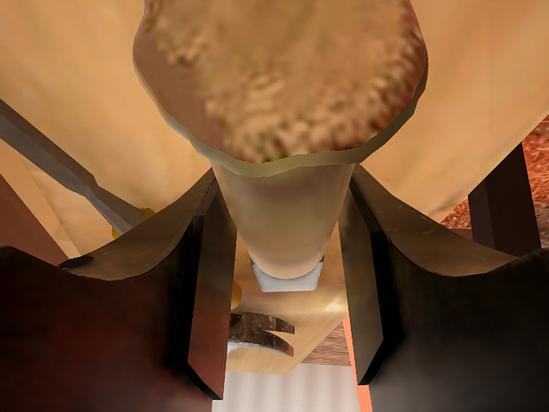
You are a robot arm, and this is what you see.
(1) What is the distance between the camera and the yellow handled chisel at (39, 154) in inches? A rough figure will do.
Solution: 6 inches
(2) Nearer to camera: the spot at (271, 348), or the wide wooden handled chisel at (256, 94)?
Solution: the wide wooden handled chisel at (256, 94)
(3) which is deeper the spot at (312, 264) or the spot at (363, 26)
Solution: the spot at (312, 264)
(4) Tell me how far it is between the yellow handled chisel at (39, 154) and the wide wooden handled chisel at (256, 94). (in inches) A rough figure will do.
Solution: 4 inches
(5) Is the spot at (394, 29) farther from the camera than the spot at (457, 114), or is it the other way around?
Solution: the spot at (457, 114)
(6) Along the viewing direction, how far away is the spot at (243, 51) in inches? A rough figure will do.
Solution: 3 inches
